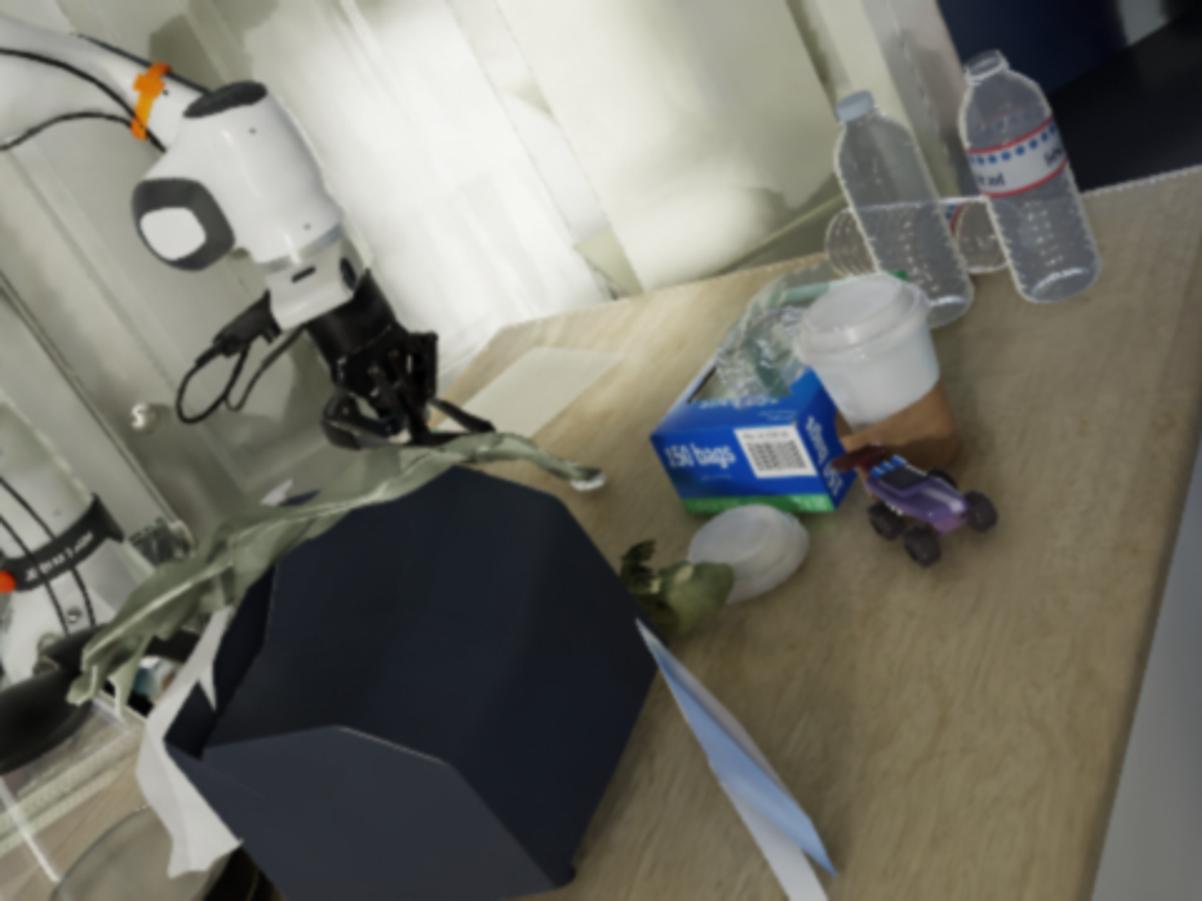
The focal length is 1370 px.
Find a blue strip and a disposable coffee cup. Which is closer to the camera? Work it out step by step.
Blue strip: at (699, 709), depth ≈ 74.4 cm
Disposable coffee cup: at (897, 379), depth ≈ 90.1 cm
Comparison: 74.4 < 90.1
Closer to the camera: blue strip
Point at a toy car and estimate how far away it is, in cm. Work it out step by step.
Pixel: (922, 489)
Edge pixels: (880, 537), (931, 468)
Size in pixels = √((931 - 880)² + (537 - 468)²) = 86 px
True size ≈ 5.8 cm
Depth = focal length × true size / size in pixels = 1370 × 5.8 / 86 = 92.4 cm
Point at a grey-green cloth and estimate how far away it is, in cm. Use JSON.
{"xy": [234, 554], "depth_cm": 67.2}
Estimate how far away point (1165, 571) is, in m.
0.786
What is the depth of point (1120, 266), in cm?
104.6
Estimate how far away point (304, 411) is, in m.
2.169
